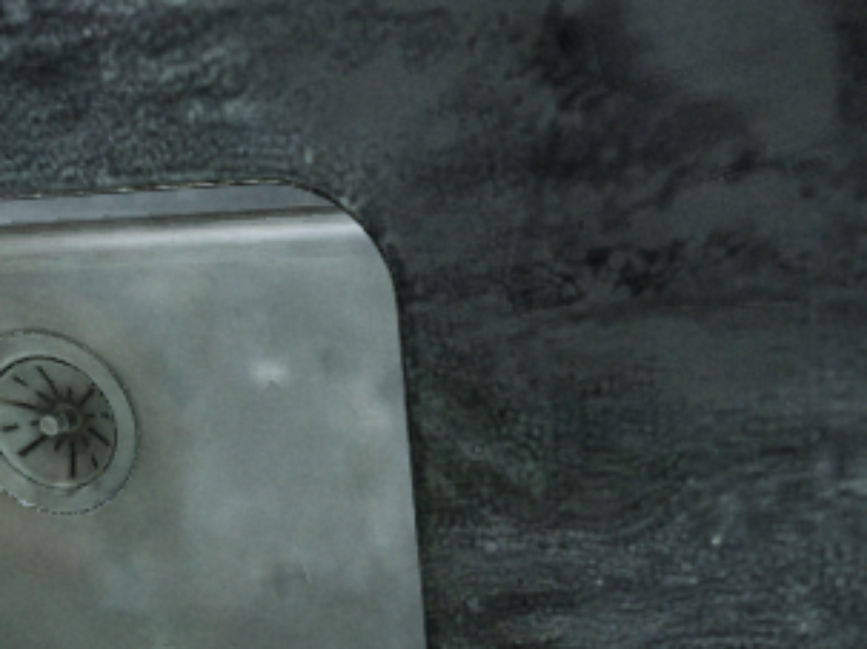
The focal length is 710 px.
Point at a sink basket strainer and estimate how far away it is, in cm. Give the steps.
Position in the image: (67, 415)
Edge pixels: (2, 374), (102, 474)
Apparent size = √((102 − 2)² + (474 − 374)²) = 141 px
Physical size ≈ 8.4 cm
Distance from the camera = focal length × physical size ÷ apparent size = 710 × 8.4 ÷ 141 = 42.3 cm
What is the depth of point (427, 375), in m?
0.238
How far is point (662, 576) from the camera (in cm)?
24.6
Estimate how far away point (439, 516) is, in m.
0.250
